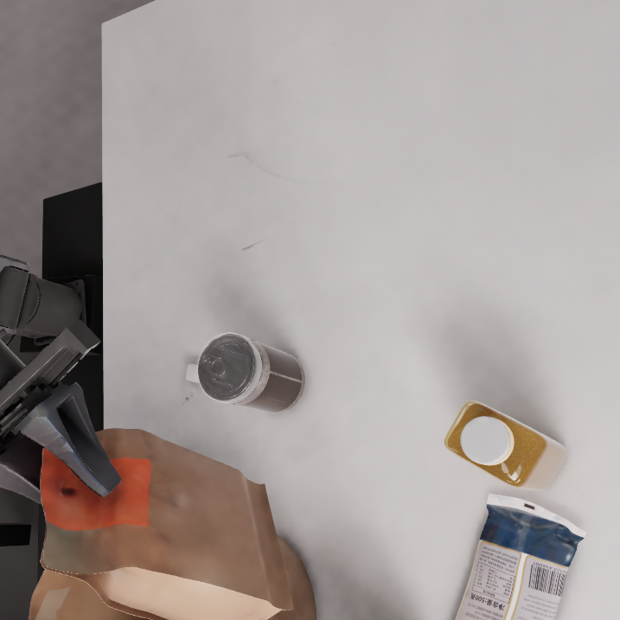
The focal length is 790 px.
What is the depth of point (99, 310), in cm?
112.5
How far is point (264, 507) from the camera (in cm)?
60.9
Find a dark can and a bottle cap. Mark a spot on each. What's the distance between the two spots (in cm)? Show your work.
Dark can: pixel (230, 378), depth ≈ 84.5 cm
Bottle cap: pixel (480, 443), depth ≈ 67.4 cm
Difference in the image plane ≈ 22.4 cm
Depth difference = 84.5 − 67.4 = 17.1 cm
Distance = √(difference in the image plane² + depth difference²) = √(22.4² + 17.1²) = 28.2 cm
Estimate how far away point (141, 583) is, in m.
0.52
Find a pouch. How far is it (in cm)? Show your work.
Position in the image: (215, 524)
Edge pixels: (40, 491), (285, 570)
Size in pixels = √((285 − 40)² + (570 − 491)²) = 257 px
Physical size ≈ 18.2 cm
Distance from the camera = focal length × physical size / size in pixels = 790 × 18.2 / 257 = 55.9 cm
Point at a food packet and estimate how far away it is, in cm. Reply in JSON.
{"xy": [516, 555], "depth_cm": 77.1}
